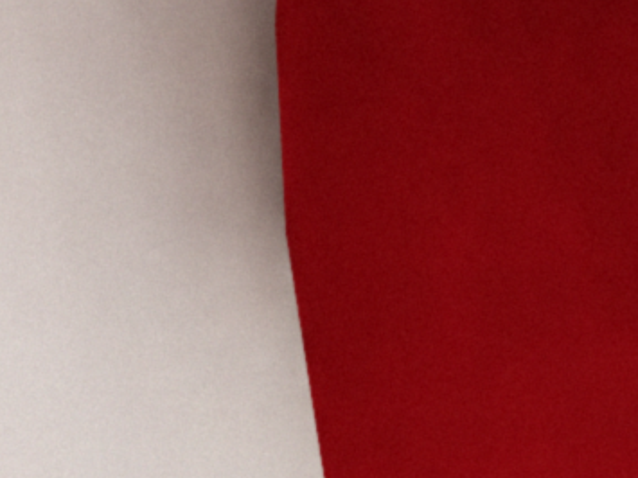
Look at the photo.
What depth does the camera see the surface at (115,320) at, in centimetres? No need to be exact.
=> ~14 centimetres
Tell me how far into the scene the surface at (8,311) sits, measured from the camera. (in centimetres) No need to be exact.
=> ~14 centimetres
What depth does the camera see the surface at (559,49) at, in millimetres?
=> ~88 millimetres
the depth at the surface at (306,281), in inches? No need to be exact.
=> ~4 inches
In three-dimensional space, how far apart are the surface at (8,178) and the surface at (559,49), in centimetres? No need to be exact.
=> ~6 centimetres
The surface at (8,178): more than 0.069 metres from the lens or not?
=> yep
